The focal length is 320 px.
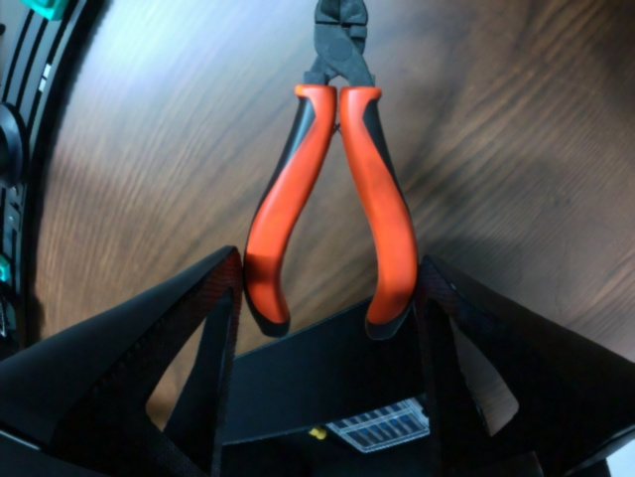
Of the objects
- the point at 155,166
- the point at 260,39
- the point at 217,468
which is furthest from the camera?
the point at 155,166

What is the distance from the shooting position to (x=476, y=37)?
4.88 inches

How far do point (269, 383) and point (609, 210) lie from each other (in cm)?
25.5

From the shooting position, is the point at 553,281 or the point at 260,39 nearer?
the point at 260,39

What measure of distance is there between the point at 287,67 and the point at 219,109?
1.62 inches

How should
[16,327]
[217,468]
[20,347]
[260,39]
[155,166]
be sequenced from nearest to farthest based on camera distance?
[217,468]
[260,39]
[155,166]
[16,327]
[20,347]

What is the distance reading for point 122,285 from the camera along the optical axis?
0.211m

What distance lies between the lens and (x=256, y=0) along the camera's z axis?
12.5 centimetres

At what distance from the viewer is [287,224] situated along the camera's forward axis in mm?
86

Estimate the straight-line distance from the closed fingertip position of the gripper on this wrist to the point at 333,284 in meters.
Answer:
0.099

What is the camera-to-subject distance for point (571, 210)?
15.8 centimetres

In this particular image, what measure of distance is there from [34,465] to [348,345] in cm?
16.5

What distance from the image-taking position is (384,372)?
14.0cm

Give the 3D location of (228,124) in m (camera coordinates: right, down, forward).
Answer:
(-0.046, -0.059, 0.155)

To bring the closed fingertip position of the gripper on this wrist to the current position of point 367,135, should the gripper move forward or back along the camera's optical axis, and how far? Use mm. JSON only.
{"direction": "back", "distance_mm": 23}

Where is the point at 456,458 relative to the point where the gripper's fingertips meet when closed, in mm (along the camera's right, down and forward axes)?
(32, 49, -33)

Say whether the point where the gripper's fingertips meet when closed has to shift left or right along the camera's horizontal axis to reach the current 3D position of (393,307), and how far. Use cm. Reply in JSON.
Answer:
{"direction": "right", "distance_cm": 1.9}

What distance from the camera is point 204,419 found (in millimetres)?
69

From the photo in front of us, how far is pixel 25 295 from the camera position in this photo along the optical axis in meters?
0.232

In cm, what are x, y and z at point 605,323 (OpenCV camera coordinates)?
(25.9, 7.6, 19.8)

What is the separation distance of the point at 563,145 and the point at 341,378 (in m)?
0.180

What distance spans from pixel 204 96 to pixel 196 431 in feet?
0.491

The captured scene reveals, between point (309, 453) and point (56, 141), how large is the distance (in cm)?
36.8

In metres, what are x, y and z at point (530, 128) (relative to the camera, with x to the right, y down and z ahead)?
(0.116, -0.060, 0.141)

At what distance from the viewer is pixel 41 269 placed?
0.215 m

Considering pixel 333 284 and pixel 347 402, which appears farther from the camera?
pixel 333 284

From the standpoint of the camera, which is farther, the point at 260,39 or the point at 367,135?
the point at 260,39
